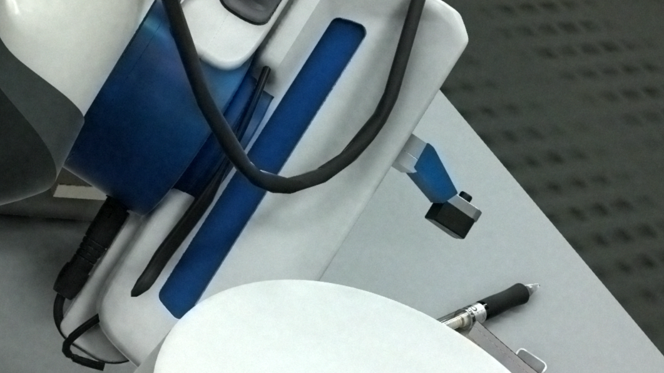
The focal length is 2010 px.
How far back from the lens is the spot at pixel (249, 30)? [centimetres] Just the number.
80.8
Do you think the spot at pixel (34, 344) or the spot at pixel (154, 162) is closer to the camera?
spot at pixel (154, 162)
Need the camera-distance difference: the spot at pixel (343, 250) minus the spot at pixel (233, 267). [centimetres] Just the number.
28.0
What distance is the spot at pixel (127, 187) from the camera at? [centimetres] Just the number.
81.1
